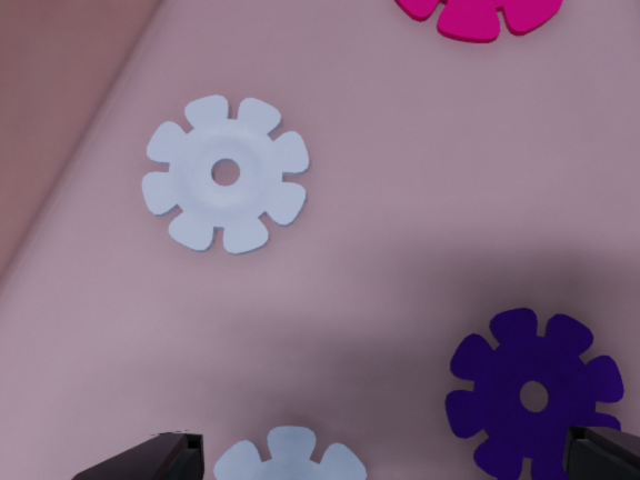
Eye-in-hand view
- the point at (x=381, y=107) to the purple snowflake block at (x=492, y=382) straight line: 57 millimetres
- depth reading for the white snowflake block at (x=259, y=162): 157 millimetres
- range the white snowflake block at (x=259, y=162) to the point at (x=595, y=225): 65 millimetres
- the point at (x=381, y=107) z-depth: 161 millimetres
- true distance the point at (x=92, y=73) to the point at (x=295, y=318): 60 millimetres
- camera depth of the purple snowflake block at (x=492, y=382): 146 millimetres
